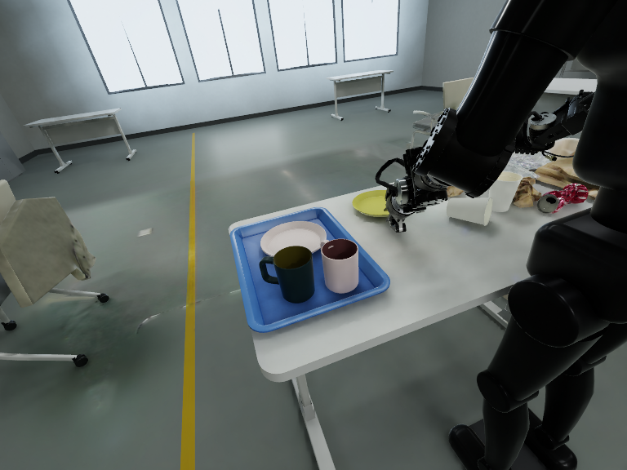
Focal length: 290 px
Operator: Is the surface at (382, 355) nearer to the camera than the red can near (570, 196), or the other way round?
Robot: red can near (570, 196)
Operator: For this image, determine the depth of the pink mug near (338, 271). Use centimetres.
Robot: 60.1
Operator: is the white paper cup near (464, 207) further away than 42 cm from cam
Answer yes or no.
Robot: Yes
Operator: Not the pixel distance, the real one: how far is the dark green mug near (286, 265) from the red can near (570, 196)? Use centimetres.
Robot: 82.9
Operator: Estimate how far the chair near (26, 253) lies from the white paper cup near (464, 207) in the physical scene. Use centimetres.
Robot: 173.2
Operator: Does the chair near (26, 253) or the surface at (480, 212) sit farther from the camera?
Robot: chair near (26, 253)
Operator: What's the depth to the dark green mug near (286, 265)? Use centimetres.
Robot: 65.2
